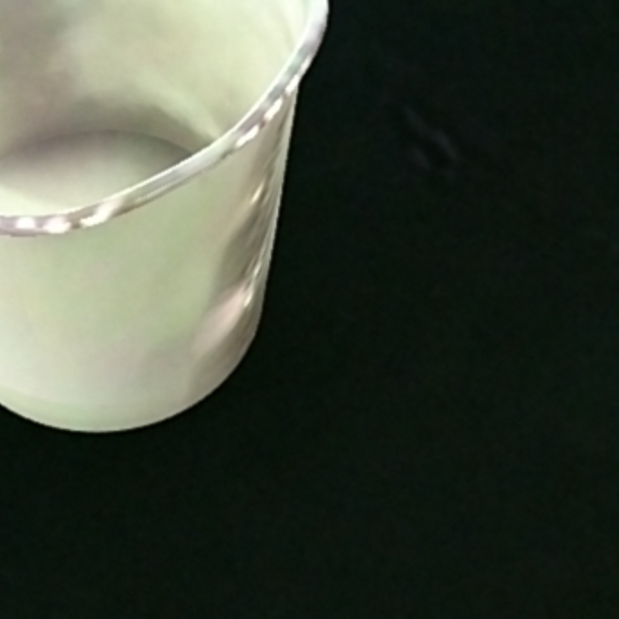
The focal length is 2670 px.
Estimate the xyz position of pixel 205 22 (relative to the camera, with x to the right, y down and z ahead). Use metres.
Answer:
(-0.016, -0.045, 0.421)

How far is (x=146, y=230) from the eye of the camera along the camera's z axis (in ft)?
1.222

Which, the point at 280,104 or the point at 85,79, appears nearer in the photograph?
the point at 280,104

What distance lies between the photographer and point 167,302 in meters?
0.396

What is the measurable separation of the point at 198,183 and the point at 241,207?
0.019 metres

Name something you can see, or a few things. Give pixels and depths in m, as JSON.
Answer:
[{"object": "white cup", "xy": [103, 139], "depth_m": 0.452}]

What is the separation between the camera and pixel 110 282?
38.1 cm

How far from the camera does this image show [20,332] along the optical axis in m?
0.396

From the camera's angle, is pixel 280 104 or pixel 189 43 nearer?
pixel 280 104

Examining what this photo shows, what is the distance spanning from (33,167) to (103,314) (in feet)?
0.217

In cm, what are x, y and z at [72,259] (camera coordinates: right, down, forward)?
(-3.3, -0.7, 37.1)

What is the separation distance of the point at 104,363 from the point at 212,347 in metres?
0.022

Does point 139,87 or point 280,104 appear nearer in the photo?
point 280,104

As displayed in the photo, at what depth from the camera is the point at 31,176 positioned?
44.8 cm

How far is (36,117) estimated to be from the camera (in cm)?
44.7

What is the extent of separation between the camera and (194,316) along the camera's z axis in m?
0.406

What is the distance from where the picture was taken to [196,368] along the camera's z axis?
0.423m
